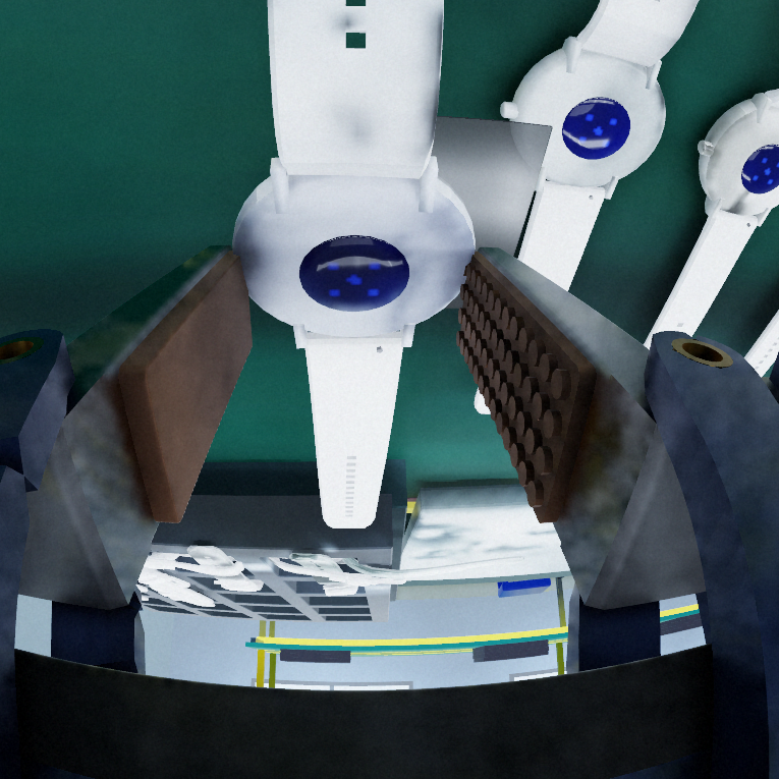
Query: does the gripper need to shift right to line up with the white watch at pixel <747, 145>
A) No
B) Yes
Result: B
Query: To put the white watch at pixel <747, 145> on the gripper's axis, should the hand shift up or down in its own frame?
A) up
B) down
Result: A
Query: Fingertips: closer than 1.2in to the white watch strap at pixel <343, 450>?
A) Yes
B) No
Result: B
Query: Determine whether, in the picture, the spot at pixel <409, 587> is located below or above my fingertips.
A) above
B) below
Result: B
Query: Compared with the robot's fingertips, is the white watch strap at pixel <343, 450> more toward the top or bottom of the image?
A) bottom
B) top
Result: A
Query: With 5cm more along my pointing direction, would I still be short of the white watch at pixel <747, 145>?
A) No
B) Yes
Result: A
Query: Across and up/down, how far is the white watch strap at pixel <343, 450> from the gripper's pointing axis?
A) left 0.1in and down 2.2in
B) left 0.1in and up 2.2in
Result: A
